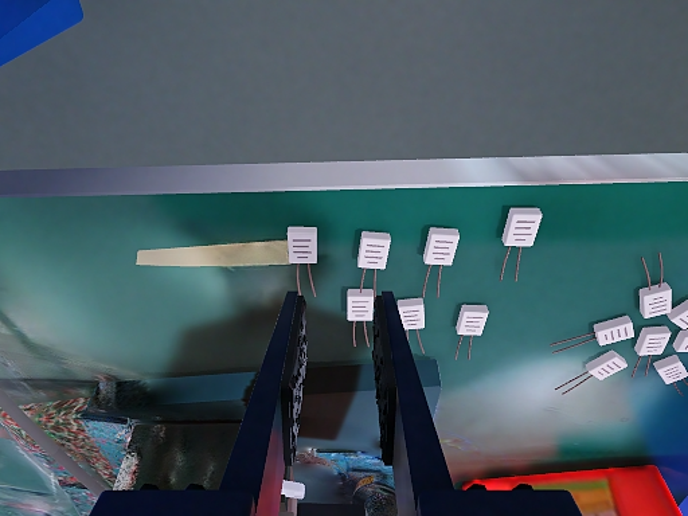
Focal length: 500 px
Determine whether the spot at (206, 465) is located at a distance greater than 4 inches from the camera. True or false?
True
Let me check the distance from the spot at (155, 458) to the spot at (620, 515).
10.0 inches
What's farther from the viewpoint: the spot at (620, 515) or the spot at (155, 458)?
The spot at (620, 515)
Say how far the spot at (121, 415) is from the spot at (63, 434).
1.4 inches
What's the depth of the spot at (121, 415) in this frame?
9.4 inches
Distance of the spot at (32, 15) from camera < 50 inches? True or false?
True
